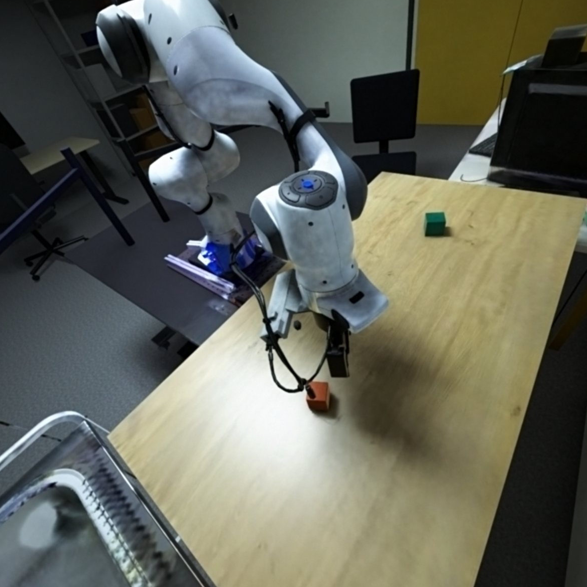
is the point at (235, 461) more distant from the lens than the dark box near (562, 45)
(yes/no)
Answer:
No
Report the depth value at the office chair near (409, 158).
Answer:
About 211.4 cm
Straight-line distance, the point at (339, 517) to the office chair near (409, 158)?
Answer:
About 221.9 cm
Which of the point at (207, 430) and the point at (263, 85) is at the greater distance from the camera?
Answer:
The point at (207, 430)
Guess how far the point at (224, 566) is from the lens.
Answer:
About 46.2 cm
